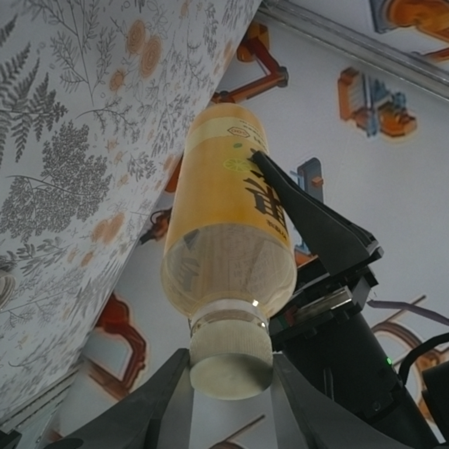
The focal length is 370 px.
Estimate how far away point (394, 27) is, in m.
0.62
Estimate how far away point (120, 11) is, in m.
0.28
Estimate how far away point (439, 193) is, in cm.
66.3
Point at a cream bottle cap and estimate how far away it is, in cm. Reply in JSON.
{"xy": [246, 354], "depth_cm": 12.0}
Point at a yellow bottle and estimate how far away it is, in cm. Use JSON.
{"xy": [216, 282], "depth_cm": 14.7}
